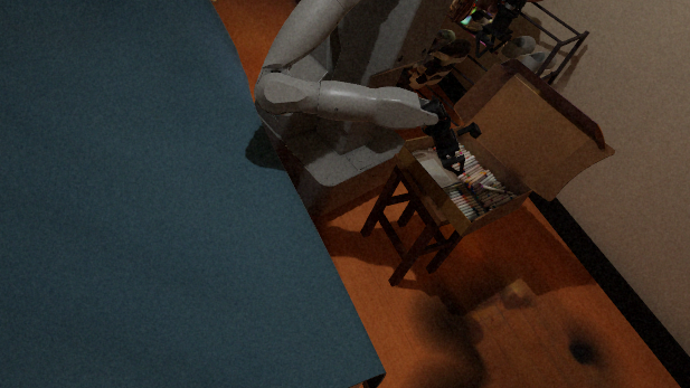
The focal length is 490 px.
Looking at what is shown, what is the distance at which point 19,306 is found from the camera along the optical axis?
3.369 ft

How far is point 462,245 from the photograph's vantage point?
84.14 inches

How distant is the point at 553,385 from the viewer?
1815mm

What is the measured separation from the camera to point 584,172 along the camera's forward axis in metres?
2.206

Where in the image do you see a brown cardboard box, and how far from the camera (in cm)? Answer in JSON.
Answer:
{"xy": [509, 119], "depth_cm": 169.7}

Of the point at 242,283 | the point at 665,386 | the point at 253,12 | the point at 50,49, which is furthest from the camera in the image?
the point at 253,12

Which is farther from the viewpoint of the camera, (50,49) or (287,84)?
(50,49)

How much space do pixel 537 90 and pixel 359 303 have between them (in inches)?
38.62

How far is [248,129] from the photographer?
157.4 cm

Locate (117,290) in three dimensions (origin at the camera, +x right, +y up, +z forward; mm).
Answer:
(-519, -220, 1116)

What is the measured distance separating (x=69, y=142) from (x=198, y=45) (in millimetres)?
619

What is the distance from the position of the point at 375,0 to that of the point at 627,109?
120.4cm

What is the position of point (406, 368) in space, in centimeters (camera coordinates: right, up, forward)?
(21.4, -60.6, 168.9)

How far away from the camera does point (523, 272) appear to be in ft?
7.023

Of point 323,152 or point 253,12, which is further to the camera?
point 253,12

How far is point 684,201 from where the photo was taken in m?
1.862

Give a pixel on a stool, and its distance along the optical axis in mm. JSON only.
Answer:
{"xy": [443, 246], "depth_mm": 1815}

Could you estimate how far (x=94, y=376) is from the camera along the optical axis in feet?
3.283

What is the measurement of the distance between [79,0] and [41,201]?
3.046 feet
